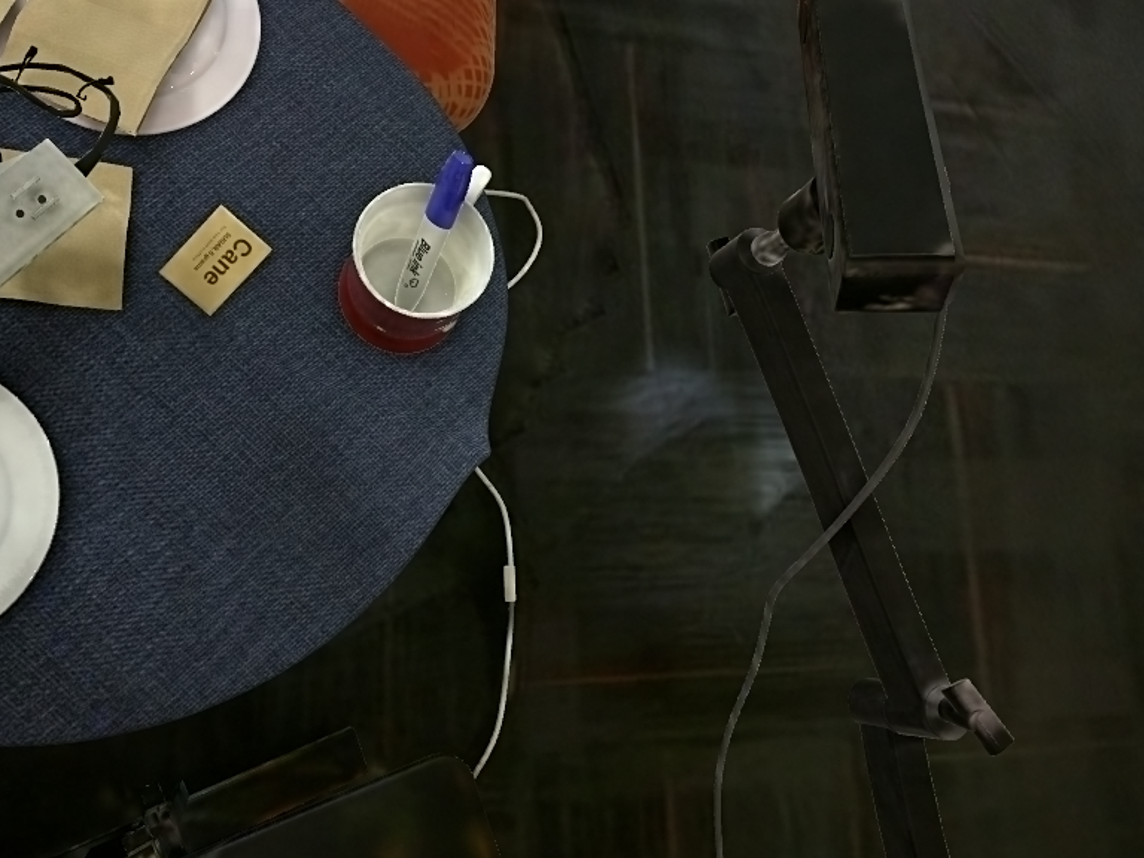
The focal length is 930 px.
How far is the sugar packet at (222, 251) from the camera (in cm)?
67.0
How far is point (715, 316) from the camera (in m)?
1.574
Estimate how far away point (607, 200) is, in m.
1.562
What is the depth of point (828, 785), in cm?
146.8
